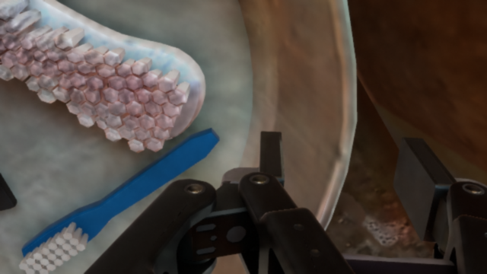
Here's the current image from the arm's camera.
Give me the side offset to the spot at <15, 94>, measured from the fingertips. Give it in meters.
Left: 0.173m
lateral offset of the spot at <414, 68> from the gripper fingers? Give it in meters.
Right: 0.041m
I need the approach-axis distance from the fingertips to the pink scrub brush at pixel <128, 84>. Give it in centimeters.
~4.4cm
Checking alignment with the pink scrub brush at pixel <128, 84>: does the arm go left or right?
Left
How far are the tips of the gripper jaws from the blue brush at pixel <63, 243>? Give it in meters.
~0.187m
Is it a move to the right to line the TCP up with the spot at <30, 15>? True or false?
False
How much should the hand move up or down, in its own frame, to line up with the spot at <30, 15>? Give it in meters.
Up: 0.045m
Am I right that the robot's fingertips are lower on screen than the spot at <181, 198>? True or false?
False
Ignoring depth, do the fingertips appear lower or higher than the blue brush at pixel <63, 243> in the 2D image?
Higher
